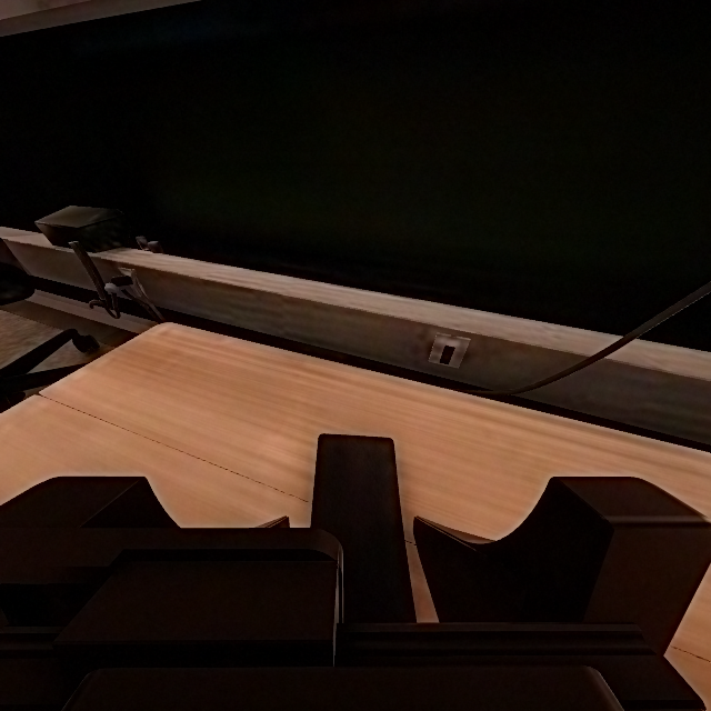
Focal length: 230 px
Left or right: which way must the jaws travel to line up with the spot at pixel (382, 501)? I'd say right.
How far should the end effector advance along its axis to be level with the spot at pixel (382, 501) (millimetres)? 9 millimetres or so.
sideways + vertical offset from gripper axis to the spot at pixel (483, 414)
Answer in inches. Go 5.0 inches right and 0.7 inches up.
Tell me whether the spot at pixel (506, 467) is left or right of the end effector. Easy: right.
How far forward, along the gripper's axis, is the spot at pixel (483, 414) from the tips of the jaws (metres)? 0.094 metres or so.
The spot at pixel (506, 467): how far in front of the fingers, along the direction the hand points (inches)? The spot at pixel (506, 467) is 2.0 inches ahead.
